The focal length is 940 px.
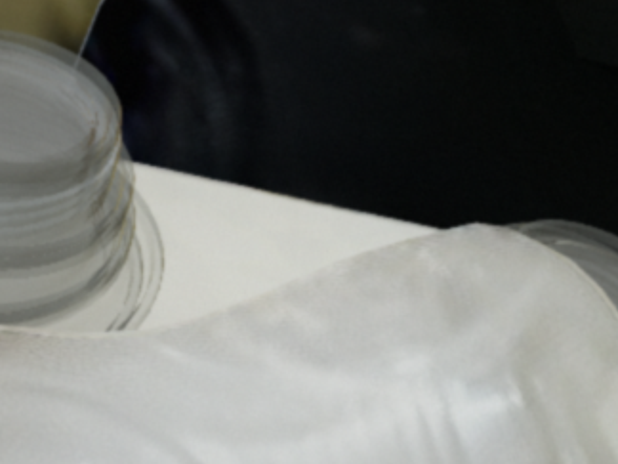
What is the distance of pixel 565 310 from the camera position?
0.494 feet

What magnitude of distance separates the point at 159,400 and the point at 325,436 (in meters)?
0.023

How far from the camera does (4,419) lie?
0.381 feet

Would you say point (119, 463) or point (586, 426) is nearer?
point (119, 463)

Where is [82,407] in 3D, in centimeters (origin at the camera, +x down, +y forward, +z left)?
(2.3, 12.3, 3.0)

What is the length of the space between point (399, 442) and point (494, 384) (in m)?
0.017

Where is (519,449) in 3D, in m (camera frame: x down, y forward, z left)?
(0.030, 0.140, -0.029)

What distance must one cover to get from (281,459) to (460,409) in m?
0.027

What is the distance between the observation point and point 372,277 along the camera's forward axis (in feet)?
0.503

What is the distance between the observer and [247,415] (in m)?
0.132

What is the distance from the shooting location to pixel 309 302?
5.86 inches

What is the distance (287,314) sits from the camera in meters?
0.147

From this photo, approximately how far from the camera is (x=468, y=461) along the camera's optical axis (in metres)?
0.138

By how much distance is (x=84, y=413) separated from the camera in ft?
0.401

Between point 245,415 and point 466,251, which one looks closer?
point 245,415

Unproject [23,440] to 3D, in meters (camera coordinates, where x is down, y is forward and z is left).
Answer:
(0.026, 0.115, 0.035)

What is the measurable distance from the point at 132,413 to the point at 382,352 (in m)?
0.038

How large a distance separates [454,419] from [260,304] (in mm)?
34

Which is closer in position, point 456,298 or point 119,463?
point 119,463

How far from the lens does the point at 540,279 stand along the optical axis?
15.4 cm
